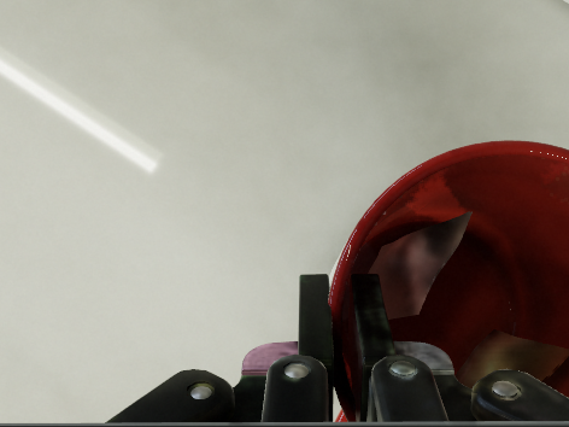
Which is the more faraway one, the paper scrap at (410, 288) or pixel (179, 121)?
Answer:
pixel (179, 121)
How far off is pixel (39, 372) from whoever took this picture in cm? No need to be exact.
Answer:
30
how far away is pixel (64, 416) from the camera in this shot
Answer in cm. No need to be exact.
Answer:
30
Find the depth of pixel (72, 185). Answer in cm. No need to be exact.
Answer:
30
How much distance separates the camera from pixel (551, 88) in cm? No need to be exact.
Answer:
30
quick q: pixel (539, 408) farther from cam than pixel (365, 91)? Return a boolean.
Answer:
False
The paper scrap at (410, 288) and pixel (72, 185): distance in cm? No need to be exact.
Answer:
14
